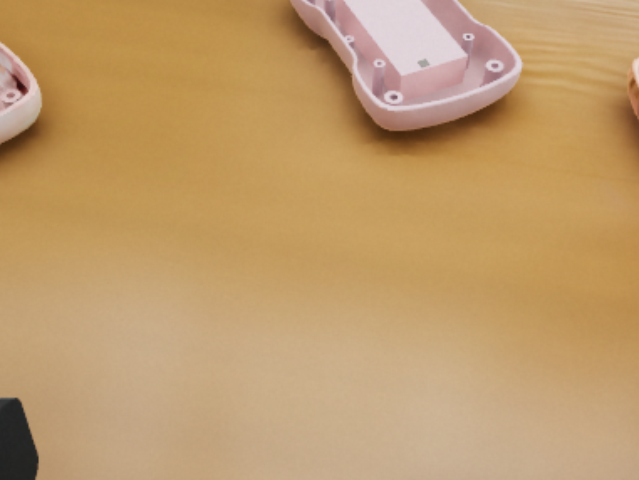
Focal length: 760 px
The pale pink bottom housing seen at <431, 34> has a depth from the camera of 26 cm.
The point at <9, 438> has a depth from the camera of 11 cm.
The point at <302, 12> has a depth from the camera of 27 cm.
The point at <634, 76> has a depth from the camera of 24 cm.
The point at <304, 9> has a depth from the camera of 27 cm.
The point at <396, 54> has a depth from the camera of 25 cm.
